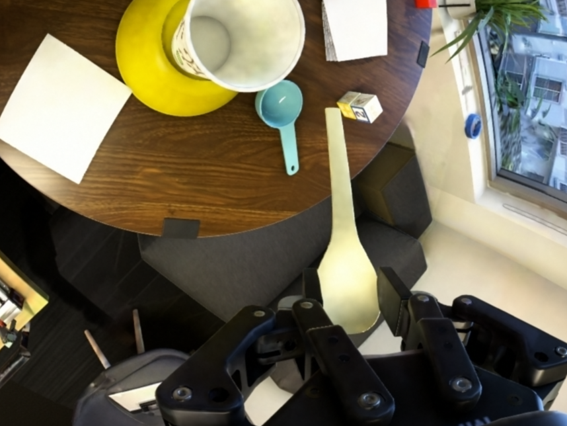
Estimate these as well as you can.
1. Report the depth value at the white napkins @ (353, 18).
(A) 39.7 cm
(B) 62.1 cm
A
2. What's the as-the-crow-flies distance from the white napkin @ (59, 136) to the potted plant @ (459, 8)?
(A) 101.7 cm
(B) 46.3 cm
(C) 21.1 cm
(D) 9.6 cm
A
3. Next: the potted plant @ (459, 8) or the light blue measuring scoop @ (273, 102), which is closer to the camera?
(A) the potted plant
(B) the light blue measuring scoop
B
